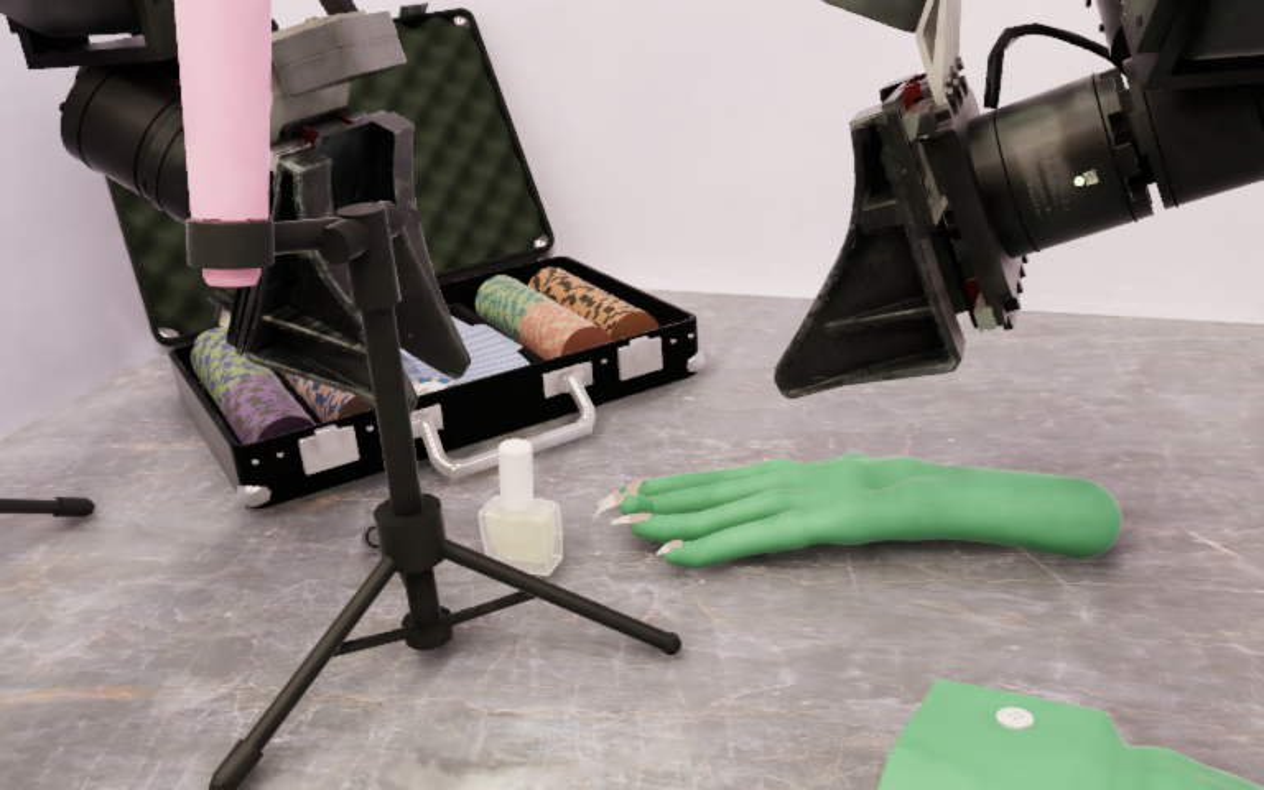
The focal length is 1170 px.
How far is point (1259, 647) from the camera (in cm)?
47.1
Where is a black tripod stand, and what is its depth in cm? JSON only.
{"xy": [418, 529], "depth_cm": 46.9}
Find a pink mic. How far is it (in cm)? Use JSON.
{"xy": [234, 86], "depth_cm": 37.1}
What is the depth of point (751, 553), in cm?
54.6
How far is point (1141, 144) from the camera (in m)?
0.408
